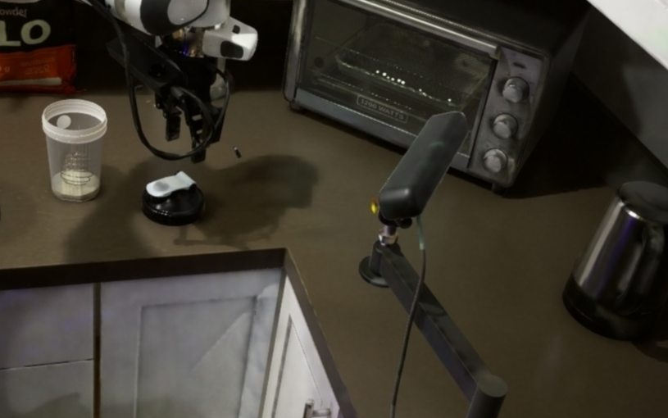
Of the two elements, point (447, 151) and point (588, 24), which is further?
point (588, 24)

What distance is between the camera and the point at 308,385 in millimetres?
1369

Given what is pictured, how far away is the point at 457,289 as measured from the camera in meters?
1.367

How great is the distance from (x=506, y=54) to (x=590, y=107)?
329mm

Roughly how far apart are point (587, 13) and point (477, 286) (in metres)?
0.569

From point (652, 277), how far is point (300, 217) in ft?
1.741

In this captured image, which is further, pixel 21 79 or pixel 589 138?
pixel 589 138

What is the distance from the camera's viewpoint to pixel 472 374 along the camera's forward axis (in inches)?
29.82

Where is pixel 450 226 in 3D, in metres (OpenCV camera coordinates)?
(0.188, 0.028, 1.492)

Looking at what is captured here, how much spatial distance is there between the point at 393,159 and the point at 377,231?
218mm

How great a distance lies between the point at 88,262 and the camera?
1.292 meters

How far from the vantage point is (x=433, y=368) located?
122.8 cm

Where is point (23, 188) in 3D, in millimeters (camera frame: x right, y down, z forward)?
(-472, -32, 1402)

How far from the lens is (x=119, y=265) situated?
131.1 cm

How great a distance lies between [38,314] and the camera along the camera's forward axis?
1334 millimetres

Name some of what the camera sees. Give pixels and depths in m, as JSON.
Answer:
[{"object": "toaster oven", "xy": [381, 71], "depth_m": 1.566}, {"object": "shaker", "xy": [72, 151], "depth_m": 1.330}, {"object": "black lid", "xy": [170, 209], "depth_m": 1.376}, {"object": "kettle", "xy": [644, 239], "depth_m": 1.220}]

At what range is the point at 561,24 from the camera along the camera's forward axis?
153.1 cm

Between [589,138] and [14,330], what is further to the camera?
[589,138]
